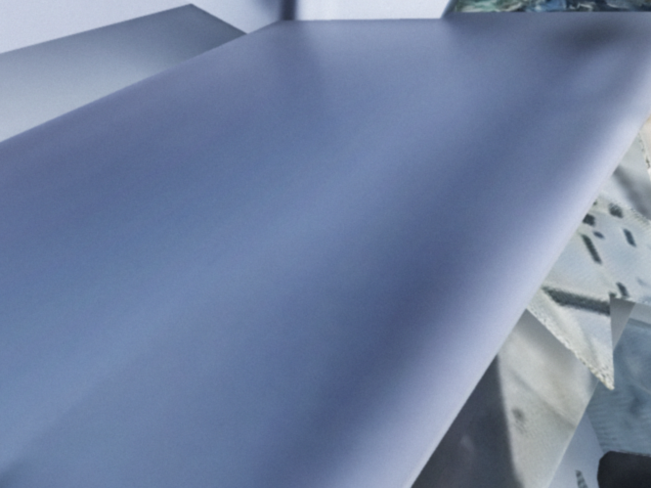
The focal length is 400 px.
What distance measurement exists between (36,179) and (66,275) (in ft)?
0.247

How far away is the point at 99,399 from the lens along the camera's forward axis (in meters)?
0.074

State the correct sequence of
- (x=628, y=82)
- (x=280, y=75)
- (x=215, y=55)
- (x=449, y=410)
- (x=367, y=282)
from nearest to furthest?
(x=449, y=410), (x=367, y=282), (x=628, y=82), (x=280, y=75), (x=215, y=55)

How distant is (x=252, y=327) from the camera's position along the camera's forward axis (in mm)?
82

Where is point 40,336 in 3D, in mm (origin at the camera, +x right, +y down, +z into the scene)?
(-64, 21, 89)

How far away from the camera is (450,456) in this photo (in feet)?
0.438

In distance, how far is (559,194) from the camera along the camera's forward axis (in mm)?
99

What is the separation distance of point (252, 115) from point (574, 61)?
128mm

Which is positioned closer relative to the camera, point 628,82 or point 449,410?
point 449,410

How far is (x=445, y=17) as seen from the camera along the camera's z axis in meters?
0.237

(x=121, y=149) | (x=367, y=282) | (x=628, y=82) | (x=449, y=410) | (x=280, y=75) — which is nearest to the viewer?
(x=449, y=410)

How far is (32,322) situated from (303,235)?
6.7 cm

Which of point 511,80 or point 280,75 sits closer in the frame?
point 511,80

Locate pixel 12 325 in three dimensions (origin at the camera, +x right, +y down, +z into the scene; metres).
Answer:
(-0.074, 0.019, 0.093)

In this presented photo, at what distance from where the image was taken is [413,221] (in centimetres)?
10.0

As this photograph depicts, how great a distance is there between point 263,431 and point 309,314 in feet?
0.080

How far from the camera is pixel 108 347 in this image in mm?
84

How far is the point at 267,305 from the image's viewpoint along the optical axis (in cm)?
8.6

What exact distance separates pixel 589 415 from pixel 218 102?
205 mm

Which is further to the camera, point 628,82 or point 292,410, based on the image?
point 628,82

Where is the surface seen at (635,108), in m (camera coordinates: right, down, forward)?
(0.093, -0.041, 0.125)

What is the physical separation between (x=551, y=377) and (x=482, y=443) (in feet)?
0.138

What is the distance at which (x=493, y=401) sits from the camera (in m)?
0.148
